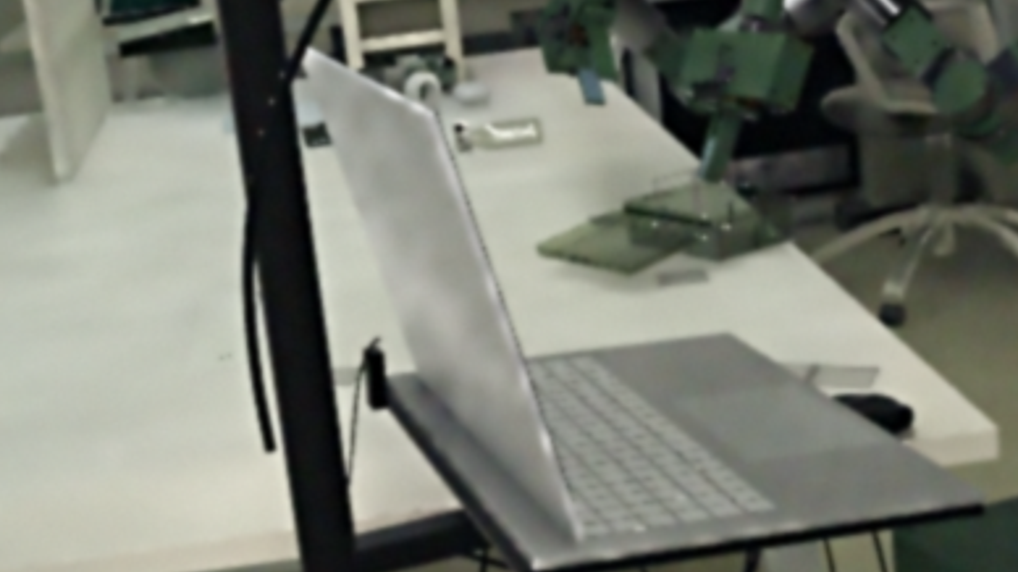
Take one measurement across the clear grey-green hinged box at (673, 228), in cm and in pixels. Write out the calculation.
Physical size ~ 27.6 cm
Edge pixels: (538, 249), (794, 210)
Size in the image = sqrt((794 - 538)**2 + (249 - 210)**2) = 259 px
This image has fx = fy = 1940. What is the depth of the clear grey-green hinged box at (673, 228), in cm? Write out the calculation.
Depth = focal length * physical size / size in the image = 1940 * 27.6 / 259 = 206.7 cm
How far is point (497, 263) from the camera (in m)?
2.146
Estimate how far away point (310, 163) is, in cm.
286.5
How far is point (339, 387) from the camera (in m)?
1.769
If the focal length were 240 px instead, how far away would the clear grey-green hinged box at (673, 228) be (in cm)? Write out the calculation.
Depth = focal length * physical size / size in the image = 240 * 27.6 / 259 = 25.6 cm
